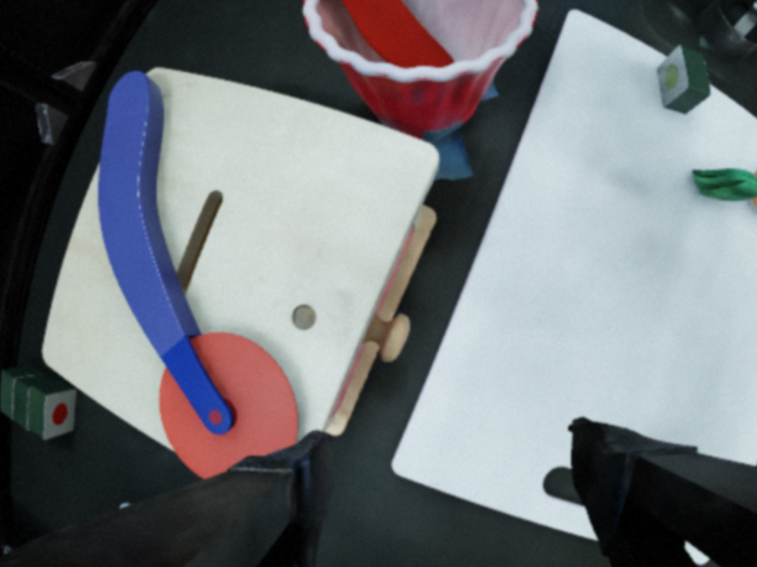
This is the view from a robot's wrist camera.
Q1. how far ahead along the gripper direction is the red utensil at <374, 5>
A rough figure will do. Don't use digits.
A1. Twelve centimetres

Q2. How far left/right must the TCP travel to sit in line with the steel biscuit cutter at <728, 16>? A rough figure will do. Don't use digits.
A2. Right by twenty-seven centimetres

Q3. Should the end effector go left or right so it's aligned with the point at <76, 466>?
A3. Left

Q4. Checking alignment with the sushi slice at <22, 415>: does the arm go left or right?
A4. Left

